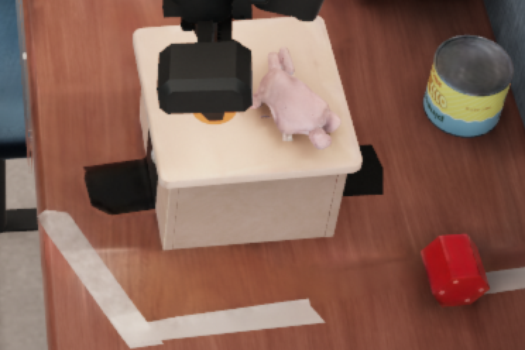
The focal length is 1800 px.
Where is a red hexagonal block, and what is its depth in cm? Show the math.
Location: (465, 268)
Edge pixels: (444, 235), (465, 304)
Size in pixels = √((465 - 444)² + (304 - 235)²) = 72 px
True size ≈ 5.5 cm
Distance from the camera = focal length × true size / size in pixels = 1800 × 5.5 / 72 = 137.5 cm
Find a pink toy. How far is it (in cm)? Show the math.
Location: (285, 88)
Edge pixels: (265, 73), (322, 149)
Size in pixels = √((322 - 265)² + (149 - 73)²) = 95 px
True size ≈ 7.5 cm
Distance from the camera = focal length × true size / size in pixels = 1800 × 7.5 / 95 = 142.1 cm
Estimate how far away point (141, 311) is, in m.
1.37
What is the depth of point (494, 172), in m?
1.46
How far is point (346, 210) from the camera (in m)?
1.44
